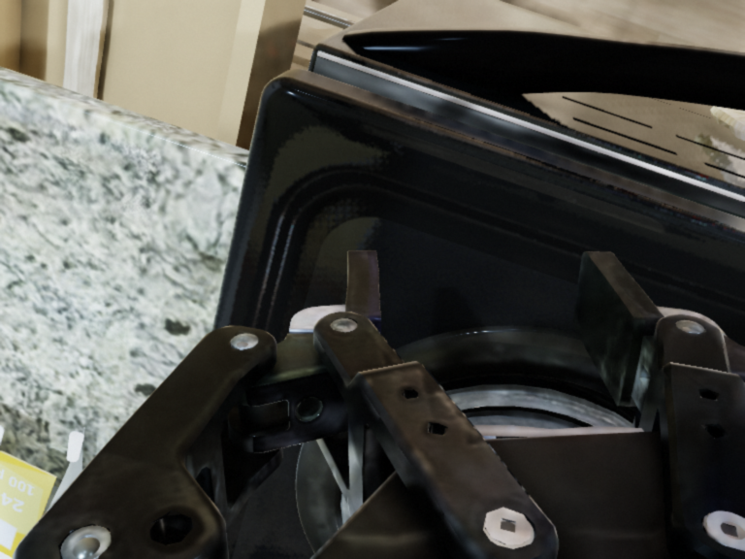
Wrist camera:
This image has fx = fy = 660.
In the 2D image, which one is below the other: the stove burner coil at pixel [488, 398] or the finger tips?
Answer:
the stove burner coil at pixel [488, 398]
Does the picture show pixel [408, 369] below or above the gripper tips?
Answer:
below
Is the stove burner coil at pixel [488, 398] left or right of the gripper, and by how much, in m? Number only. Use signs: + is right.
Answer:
+0.018
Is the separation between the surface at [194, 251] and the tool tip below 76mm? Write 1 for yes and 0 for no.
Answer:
0
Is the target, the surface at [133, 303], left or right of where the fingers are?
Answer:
left
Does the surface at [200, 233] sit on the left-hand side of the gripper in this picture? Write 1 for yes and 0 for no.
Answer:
1
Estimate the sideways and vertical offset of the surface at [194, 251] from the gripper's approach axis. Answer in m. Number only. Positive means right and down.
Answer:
(-0.112, +0.049)
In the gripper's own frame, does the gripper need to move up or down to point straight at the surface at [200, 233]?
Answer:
down
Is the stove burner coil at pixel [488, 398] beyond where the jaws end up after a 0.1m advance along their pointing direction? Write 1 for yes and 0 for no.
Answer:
0
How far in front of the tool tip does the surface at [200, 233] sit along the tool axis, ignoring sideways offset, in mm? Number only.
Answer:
137
